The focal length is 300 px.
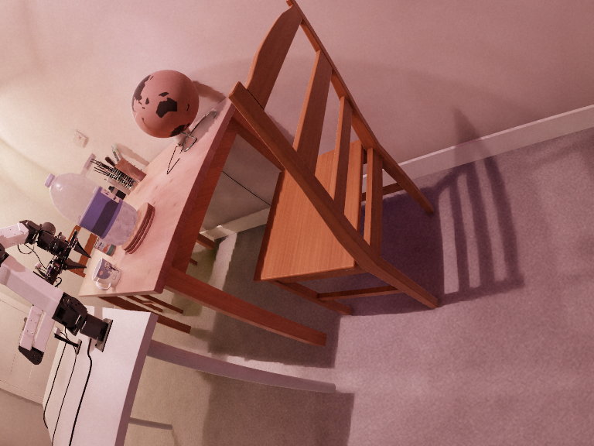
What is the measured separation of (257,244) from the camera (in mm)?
1758

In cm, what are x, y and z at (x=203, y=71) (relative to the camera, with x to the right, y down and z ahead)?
(-33.5, -53.8, 95.0)

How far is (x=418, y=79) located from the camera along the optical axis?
2.774 ft

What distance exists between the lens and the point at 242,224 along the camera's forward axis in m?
1.868

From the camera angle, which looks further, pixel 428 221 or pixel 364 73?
pixel 428 221

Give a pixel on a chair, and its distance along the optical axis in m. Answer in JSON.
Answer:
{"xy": [326, 241], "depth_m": 0.784}

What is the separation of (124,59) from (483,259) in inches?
58.42

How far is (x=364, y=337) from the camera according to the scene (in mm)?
1038

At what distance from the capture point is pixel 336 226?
1.859 feet

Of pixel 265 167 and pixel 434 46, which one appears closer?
pixel 434 46

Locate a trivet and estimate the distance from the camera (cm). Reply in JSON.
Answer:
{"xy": [132, 238], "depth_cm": 84.2}

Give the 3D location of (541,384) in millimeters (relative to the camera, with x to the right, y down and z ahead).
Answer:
(683, 452, 565)

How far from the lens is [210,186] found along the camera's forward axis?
89.4 centimetres

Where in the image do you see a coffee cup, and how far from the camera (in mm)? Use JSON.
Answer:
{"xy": [106, 274], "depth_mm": 822}

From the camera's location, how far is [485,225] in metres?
0.927

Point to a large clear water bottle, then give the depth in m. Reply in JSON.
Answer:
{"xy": [90, 198], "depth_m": 0.758}

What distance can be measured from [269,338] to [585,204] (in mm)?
1402

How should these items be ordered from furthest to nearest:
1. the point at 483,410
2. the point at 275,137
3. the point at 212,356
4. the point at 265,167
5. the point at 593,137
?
the point at 212,356
the point at 265,167
the point at 593,137
the point at 483,410
the point at 275,137

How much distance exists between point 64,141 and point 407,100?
1.818 metres

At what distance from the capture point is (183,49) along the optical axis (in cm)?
87.0

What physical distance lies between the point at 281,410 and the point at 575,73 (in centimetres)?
168.1

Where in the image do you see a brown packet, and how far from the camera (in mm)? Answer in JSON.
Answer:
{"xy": [126, 166], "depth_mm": 1307}
